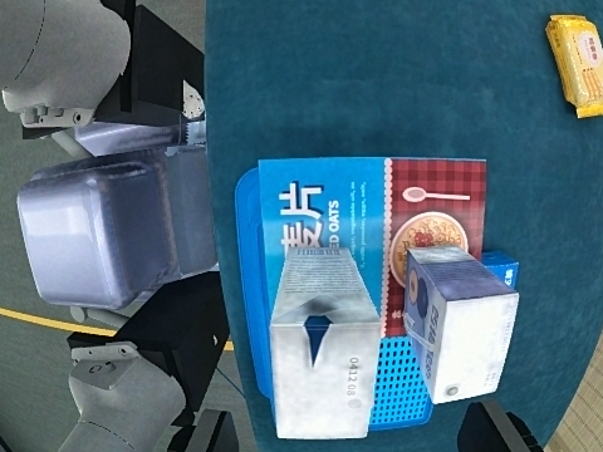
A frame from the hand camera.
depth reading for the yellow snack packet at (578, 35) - 9.8 inches
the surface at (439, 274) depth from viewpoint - 6.2 inches
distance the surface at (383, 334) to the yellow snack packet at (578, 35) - 18.4 inches
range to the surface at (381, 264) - 8.4 inches
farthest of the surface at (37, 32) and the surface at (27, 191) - The surface at (27, 191)
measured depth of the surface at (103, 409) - 12.0 inches
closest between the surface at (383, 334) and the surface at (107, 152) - The surface at (383, 334)
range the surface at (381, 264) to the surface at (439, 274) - 2.3 inches
